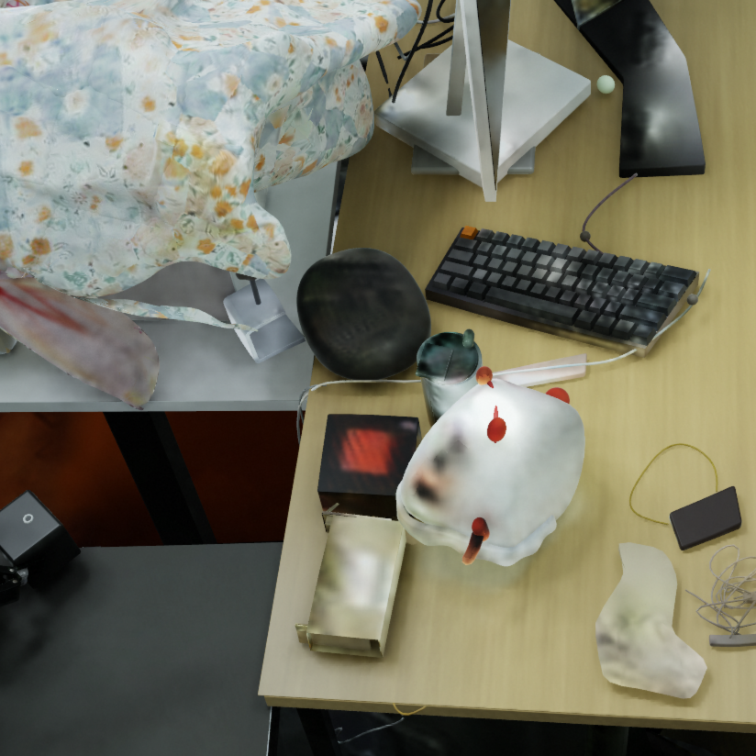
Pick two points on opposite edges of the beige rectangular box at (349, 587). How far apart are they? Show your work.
True span ≈ 16.8 cm
Opposite edges: (336, 653), (364, 515)
Apparent span = √((364 − 336)² + (653 − 515)²) = 141 px
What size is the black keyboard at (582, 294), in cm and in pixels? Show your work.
True span ≈ 32.5 cm
Opposite edges: (439, 264), (675, 315)
Apparent span = √((675 − 439)² + (315 − 264)²) = 241 px
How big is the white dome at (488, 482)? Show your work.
True span ≈ 20.8 cm
Opposite edges: (455, 550), (535, 389)
Apparent span = √((535 − 455)² + (550 − 389)²) = 180 px
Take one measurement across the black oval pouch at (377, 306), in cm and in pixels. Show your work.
True span ≈ 16.5 cm
Opposite edges: (307, 342), (419, 286)
Apparent span = √((419 − 307)² + (342 − 286)²) = 125 px
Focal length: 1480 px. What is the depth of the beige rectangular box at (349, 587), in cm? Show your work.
Distance = focal length × true span / apparent span = 1480 × 16.8 / 141 = 176.3 cm
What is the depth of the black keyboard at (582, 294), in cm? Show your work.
Distance = focal length × true span / apparent span = 1480 × 32.5 / 241 = 199.6 cm
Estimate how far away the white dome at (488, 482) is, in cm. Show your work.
Distance = focal length × true span / apparent span = 1480 × 20.8 / 180 = 171.0 cm
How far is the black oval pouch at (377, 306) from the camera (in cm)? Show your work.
Distance = focal length × true span / apparent span = 1480 × 16.5 / 125 = 195.4 cm
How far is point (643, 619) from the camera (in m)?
1.700
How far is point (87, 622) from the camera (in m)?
1.801
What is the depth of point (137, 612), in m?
1.804
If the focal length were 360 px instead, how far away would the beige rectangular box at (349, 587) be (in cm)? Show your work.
Distance = focal length × true span / apparent span = 360 × 16.8 / 141 = 42.9 cm
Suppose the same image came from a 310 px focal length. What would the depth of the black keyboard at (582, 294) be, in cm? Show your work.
Distance = focal length × true span / apparent span = 310 × 32.5 / 241 = 41.8 cm
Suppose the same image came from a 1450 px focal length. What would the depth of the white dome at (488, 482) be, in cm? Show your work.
Distance = focal length × true span / apparent span = 1450 × 20.8 / 180 = 167.6 cm
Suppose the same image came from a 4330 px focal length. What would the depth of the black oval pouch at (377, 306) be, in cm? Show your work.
Distance = focal length × true span / apparent span = 4330 × 16.5 / 125 = 571.6 cm
